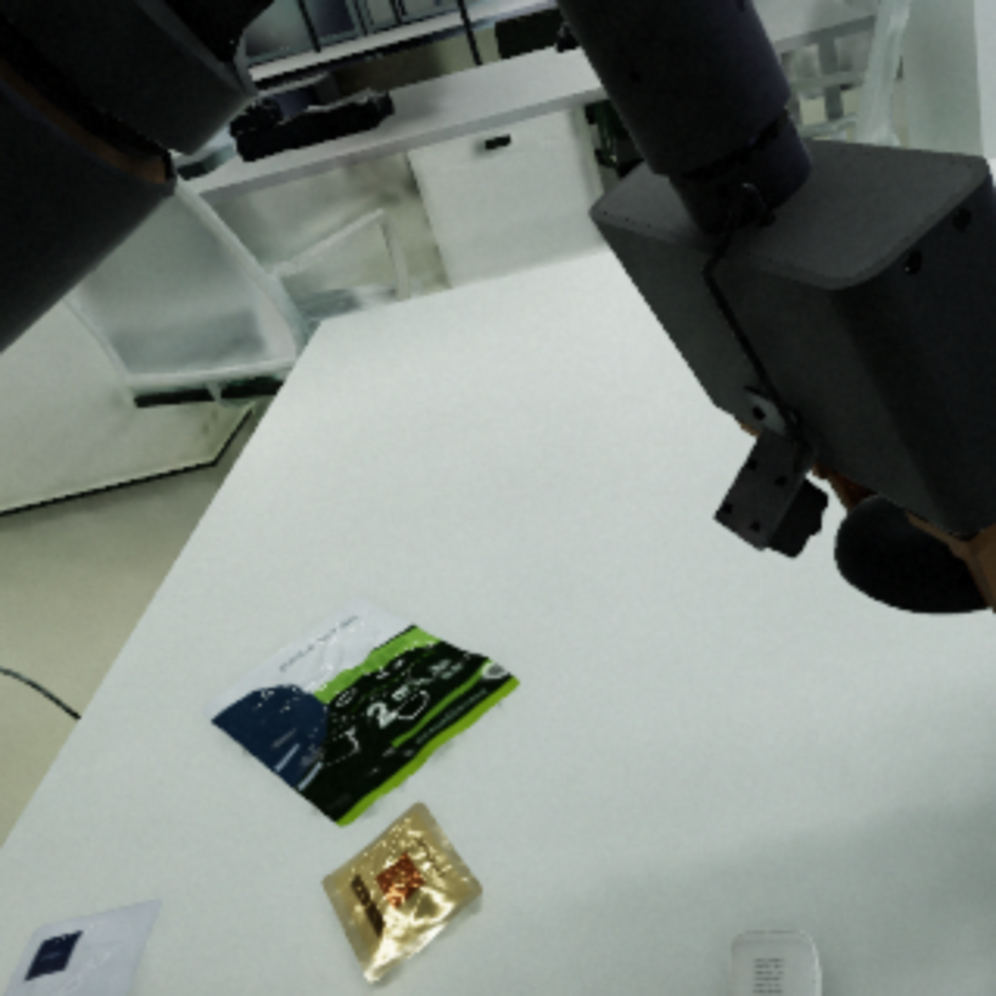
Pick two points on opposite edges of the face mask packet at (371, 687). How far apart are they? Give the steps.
Physical size ≈ 11.7 cm
Edges: (271, 771), (435, 635)
Size in pixels = √((435 - 271)² + (771 - 635)²) = 213 px
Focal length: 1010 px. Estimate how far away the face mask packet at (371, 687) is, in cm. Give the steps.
Depth = focal length × physical size / size in pixels = 1010 × 11.7 / 213 = 55.5 cm
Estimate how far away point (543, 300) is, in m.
1.101
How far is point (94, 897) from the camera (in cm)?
48.4
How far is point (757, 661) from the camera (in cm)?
51.6
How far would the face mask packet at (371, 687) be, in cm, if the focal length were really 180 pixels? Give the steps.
Depth = focal length × physical size / size in pixels = 180 × 11.7 / 213 = 9.9 cm
